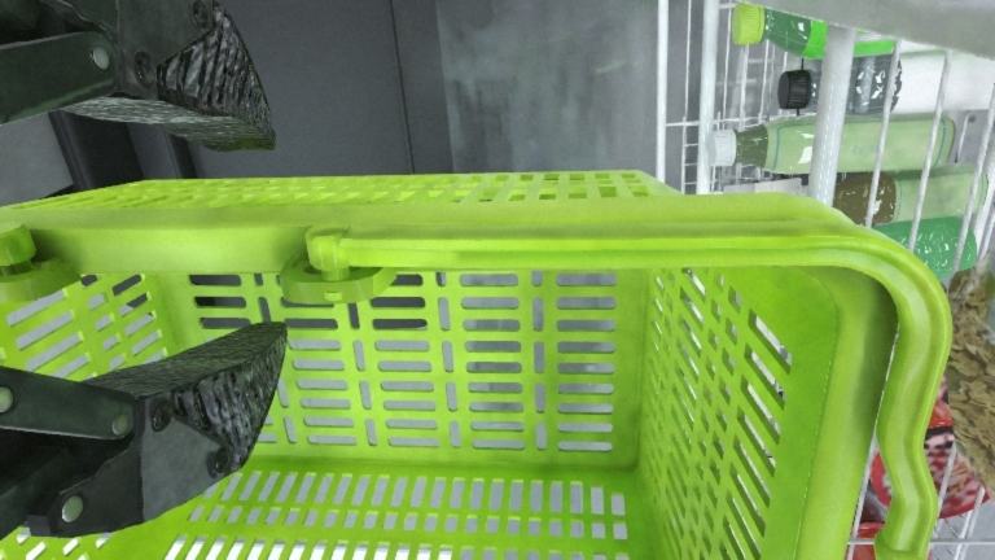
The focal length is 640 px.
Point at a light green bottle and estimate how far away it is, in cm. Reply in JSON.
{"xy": [790, 139], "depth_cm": 53.2}
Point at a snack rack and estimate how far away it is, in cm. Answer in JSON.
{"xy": [951, 22], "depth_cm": 19.7}
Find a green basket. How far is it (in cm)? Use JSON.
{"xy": [816, 283], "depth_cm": 15.1}
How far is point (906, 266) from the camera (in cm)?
12.9
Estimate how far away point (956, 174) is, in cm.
54.2
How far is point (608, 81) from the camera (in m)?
0.924
